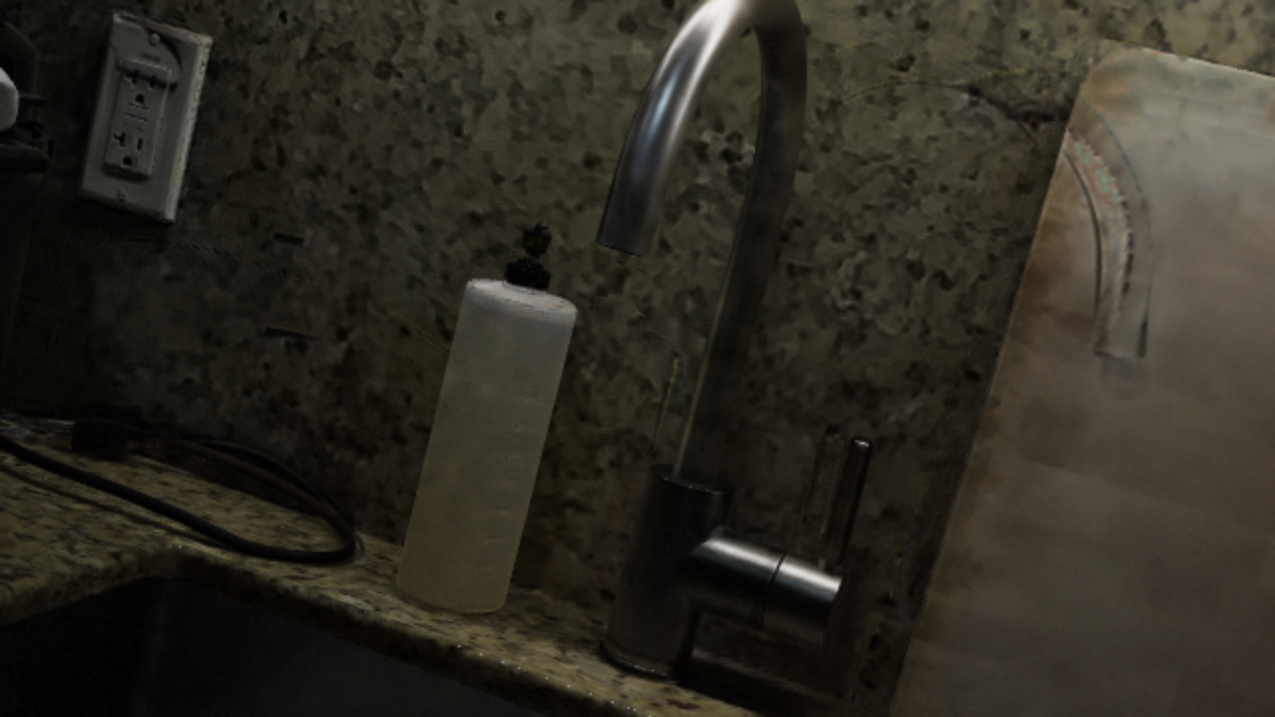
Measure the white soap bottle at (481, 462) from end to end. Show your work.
Actual size ≈ 17.7 cm
Edges: (444, 613), (523, 293)
Size in the image = √((523 − 444)² + (613 − 293)²) = 330 px
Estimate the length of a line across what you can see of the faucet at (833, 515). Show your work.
Actual size ≈ 11.3 cm
Edges: (791, 643), (860, 436)
Size in the image = √((860 − 791)² + (643 − 436)²) = 218 px
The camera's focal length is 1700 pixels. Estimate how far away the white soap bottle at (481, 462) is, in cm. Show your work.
Depth = focal length × actual size ÷ size in the image = 1700 × 17.7 ÷ 330 = 91.2 cm
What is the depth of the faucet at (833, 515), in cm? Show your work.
Depth = focal length × actual size ÷ size in the image = 1700 × 11.3 ÷ 218 = 88.1 cm
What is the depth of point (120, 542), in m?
0.894
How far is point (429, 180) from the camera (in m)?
0.989
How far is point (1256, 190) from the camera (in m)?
0.819
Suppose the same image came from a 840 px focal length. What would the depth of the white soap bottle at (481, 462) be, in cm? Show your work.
Depth = focal length × actual size ÷ size in the image = 840 × 17.7 ÷ 330 = 45.1 cm
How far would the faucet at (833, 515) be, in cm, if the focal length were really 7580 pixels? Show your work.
Depth = focal length × actual size ÷ size in the image = 7580 × 11.3 ÷ 218 = 392.9 cm
